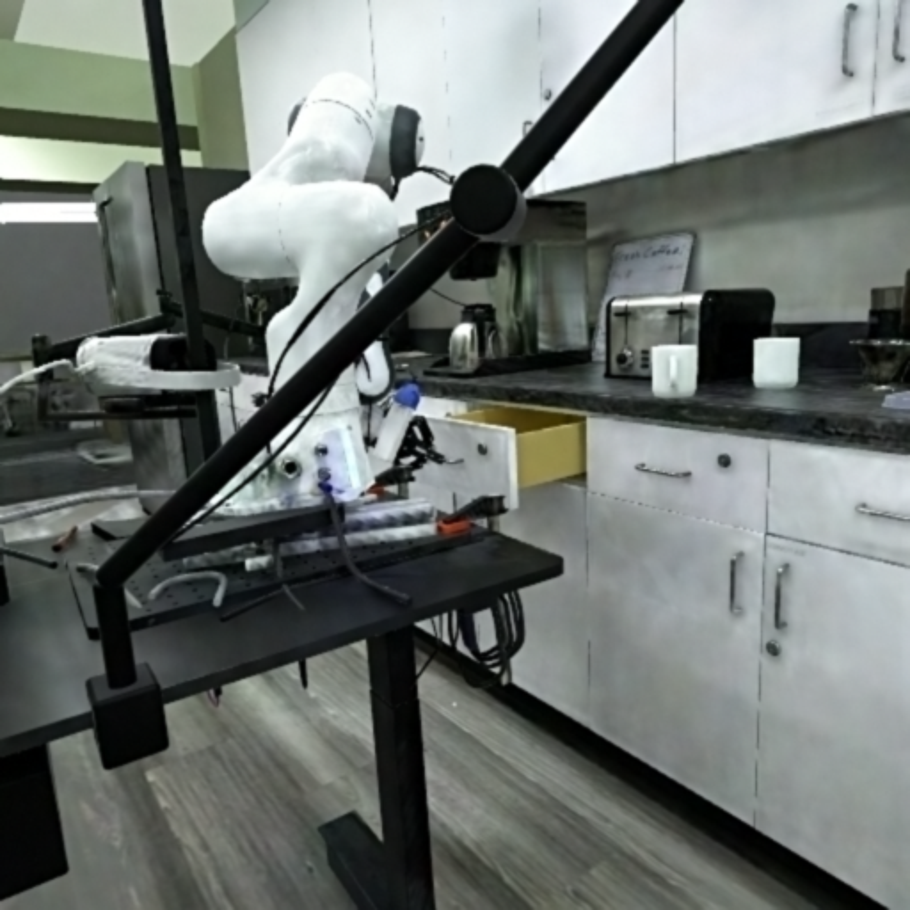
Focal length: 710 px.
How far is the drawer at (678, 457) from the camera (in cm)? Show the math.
Actual size ~ 16.2 cm
Endpoints: (672, 511), (683, 426)
Size in pixels = sqrt((683 - 672)**2 + (511 - 426)**2) = 86 px
Depth = focal length * actual size / size in pixels = 710 * 16.2 / 86 = 133.7 cm
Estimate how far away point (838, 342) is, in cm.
159.3
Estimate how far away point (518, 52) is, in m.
1.820
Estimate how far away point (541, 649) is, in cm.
169.4
